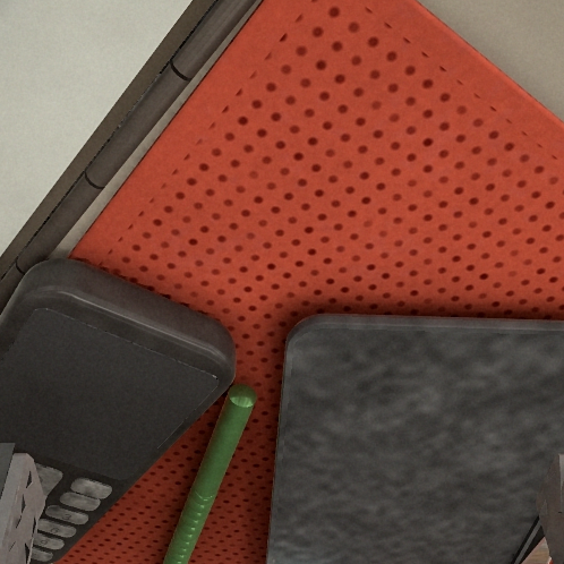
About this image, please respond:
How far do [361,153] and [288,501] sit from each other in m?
0.102

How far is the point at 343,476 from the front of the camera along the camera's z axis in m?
0.192

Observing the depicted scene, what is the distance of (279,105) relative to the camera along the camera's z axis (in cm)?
13.0

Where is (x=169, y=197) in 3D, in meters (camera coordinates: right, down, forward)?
(-0.021, -0.016, 0.143)

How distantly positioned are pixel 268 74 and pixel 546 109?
48 mm

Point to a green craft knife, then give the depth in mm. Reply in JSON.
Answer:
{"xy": [230, 425], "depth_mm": 180}

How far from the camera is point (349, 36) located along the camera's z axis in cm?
12.2

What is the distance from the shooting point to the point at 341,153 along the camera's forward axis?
0.137m

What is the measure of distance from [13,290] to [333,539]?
0.114 metres

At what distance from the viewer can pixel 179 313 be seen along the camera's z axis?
156 millimetres

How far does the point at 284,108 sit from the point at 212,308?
0.050 meters

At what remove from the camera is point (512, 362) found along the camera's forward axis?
0.163m

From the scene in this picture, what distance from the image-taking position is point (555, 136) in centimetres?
13.6

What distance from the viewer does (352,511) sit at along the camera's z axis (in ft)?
0.669

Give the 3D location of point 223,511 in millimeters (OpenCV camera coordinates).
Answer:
(-17, 66, 221)

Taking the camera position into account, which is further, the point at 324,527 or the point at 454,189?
the point at 324,527

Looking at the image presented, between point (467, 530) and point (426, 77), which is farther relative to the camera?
point (467, 530)

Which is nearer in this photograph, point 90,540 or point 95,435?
point 95,435
